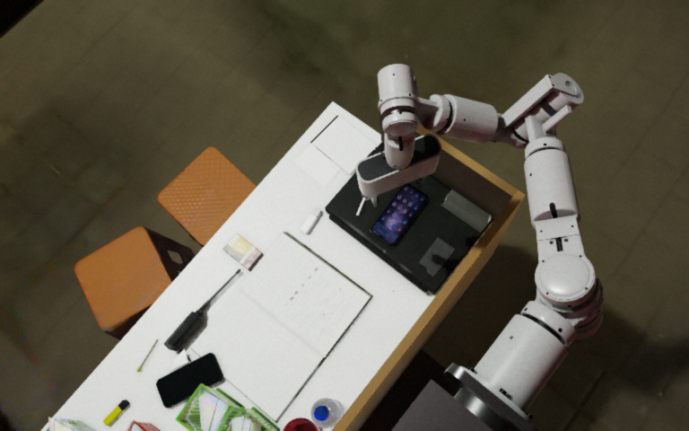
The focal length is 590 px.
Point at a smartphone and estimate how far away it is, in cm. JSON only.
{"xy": [390, 226], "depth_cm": 150.7}
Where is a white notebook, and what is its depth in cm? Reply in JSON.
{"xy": [275, 300], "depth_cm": 151.4}
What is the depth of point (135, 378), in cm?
149.8
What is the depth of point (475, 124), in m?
1.01
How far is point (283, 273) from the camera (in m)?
1.53
